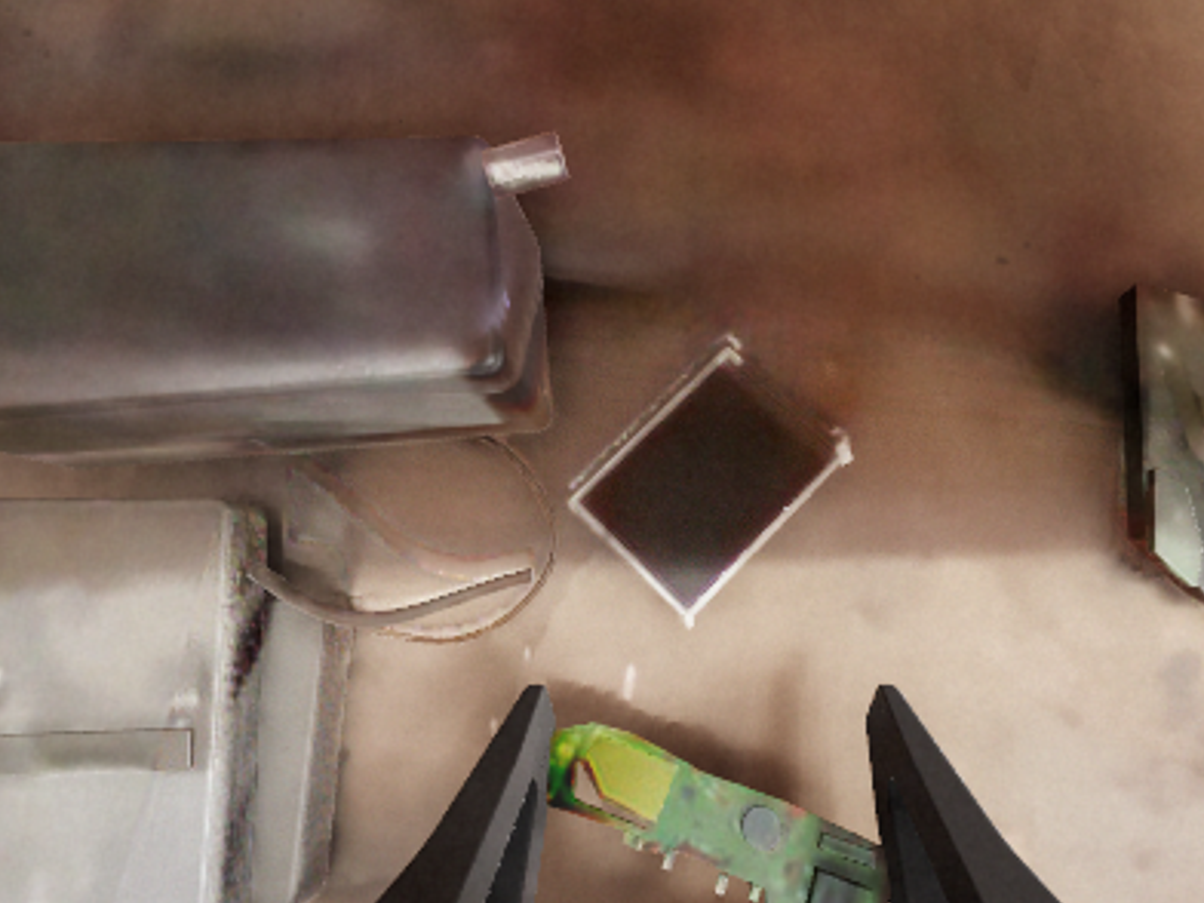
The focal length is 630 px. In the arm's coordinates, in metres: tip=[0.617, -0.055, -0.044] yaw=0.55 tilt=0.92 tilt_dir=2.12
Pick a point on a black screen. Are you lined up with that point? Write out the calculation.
Black screen: at (711, 477)
Where the gripper would land if it went straight down: (707, 679)
Gap right in the image ≈ 0.001 m
Gap up in the image ≈ 0.049 m
Image right, in the arm's axes = (cos(yaw), sin(yaw)) = (cos(0.55), sin(0.55)) = (0.853, 0.523)
Image up, in the arm's axes = (-sin(yaw), cos(yaw)) = (-0.523, 0.853)
Move = gap right × image right + gap up × image up = 0.001 × (0.853, 0.523) + 0.049 × (-0.523, 0.853) = (-0.025, 0.042) m
Goal = tip + move = (0.617, -0.055) + (-0.025, 0.042) = (0.592, -0.013) m
Distance to move = √((-0.025)² + 0.042²) = 0.049 m
Lined up (within 0.02 m)? 0.049 ≥ 0.02, so no
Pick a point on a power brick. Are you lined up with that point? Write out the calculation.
Power brick: at (397, 241)
Where the gripper would land if it went straight down: (707, 679)
Gap right in the image ≈ -0.064 m
Gap up in the image ≈ 0.091 m
Image right, in the arm's axes = (cos(yaw), sin(yaw)) = (cos(0.55), sin(0.55)) = (0.853, 0.523)
Image up, in the arm's axes = (-sin(yaw), cos(yaw)) = (-0.523, 0.853)
Move = gap right × image right + gap up × image up = -0.064 × (0.853, 0.523) + 0.091 × (-0.523, 0.853) = (-0.102, 0.044) m
Goal = tip + move = (0.617, -0.055) + (-0.102, 0.044) = (0.515, -0.011) m
Distance to move = √((-0.102)² + 0.044²) = 0.111 m
Lined up (within 0.02 m)? 0.111 ≥ 0.02, so no
